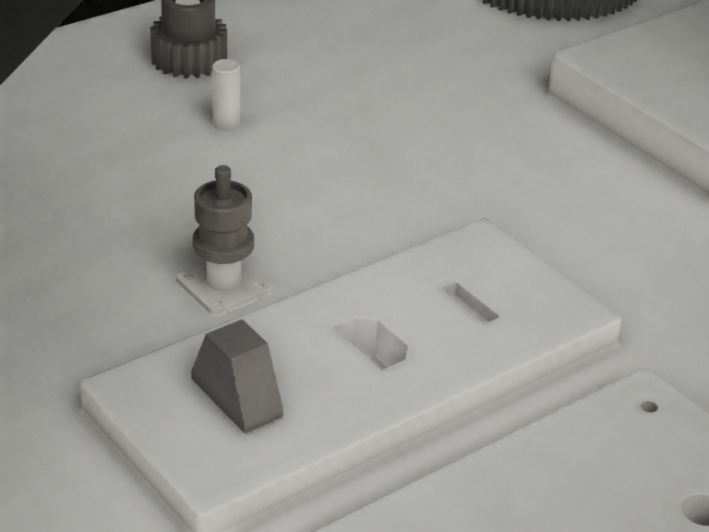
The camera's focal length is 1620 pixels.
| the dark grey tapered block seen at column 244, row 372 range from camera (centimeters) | 33.5 |
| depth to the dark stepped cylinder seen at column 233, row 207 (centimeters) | 37.4 |
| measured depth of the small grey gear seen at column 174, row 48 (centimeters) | 47.0 |
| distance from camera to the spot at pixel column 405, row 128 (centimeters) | 45.7 |
